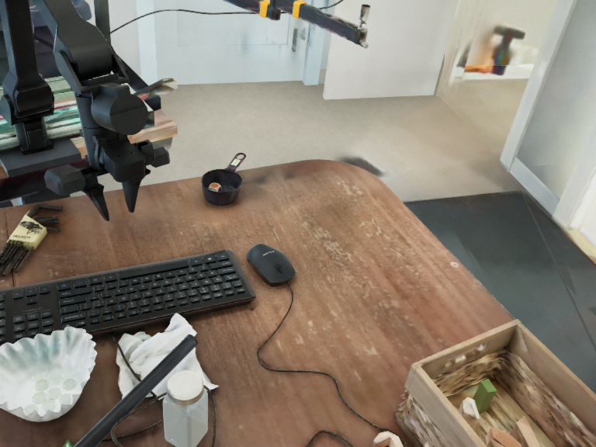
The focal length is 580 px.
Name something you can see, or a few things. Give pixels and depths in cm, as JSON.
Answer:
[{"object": "black computer mouse", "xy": [281, 271], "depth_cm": 100.2}, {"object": "black cup", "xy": [229, 192], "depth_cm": 113.9}, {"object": "long black rod", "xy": [102, 430], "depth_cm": 70.8}, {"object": "dark cable", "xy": [154, 425], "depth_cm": 76.3}]

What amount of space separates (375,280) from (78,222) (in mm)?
556

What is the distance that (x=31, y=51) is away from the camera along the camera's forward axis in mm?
1031

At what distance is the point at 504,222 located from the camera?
8.247 ft

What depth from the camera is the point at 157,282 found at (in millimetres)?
955

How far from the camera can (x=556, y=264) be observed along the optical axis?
91.60 inches

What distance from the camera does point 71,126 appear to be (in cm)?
121.2

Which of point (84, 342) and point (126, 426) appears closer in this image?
point (126, 426)

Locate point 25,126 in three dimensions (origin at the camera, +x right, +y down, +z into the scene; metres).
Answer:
(-0.523, -0.185, 1.119)

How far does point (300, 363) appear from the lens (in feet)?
2.882

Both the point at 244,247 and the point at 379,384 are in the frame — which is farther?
the point at 244,247

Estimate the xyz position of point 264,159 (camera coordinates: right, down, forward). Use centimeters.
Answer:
(-15.7, -29.8, 272.1)

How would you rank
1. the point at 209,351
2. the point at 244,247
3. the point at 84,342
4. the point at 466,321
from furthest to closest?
the point at 244,247, the point at 466,321, the point at 209,351, the point at 84,342

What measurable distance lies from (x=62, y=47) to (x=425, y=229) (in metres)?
0.732

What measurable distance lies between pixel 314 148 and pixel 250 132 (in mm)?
336

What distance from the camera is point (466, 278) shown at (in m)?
1.068

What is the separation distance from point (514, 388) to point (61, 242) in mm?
786

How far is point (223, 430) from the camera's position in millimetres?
779
